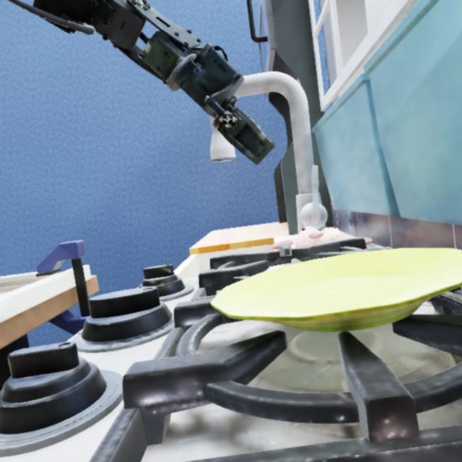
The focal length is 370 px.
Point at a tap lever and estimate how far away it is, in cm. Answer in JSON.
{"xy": [317, 217], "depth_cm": 47.2}
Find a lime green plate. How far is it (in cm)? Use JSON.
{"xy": [282, 293], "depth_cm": 15.5}
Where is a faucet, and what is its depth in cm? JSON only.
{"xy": [277, 80], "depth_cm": 50.1}
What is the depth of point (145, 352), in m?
0.175
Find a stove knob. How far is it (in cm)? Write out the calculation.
Location: (37, 382)
Edge pixels: (33, 347), (53, 425)
Span in pixels = sqrt((53 - 33)^2 + (425 - 347)^2) = 81 px
Real span: about 2.8 cm
Depth = focal length * real span / span in pixels = 370 * 2.8 / 81 = 12.8 cm
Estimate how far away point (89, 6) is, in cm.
31.8
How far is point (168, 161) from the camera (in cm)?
110.0
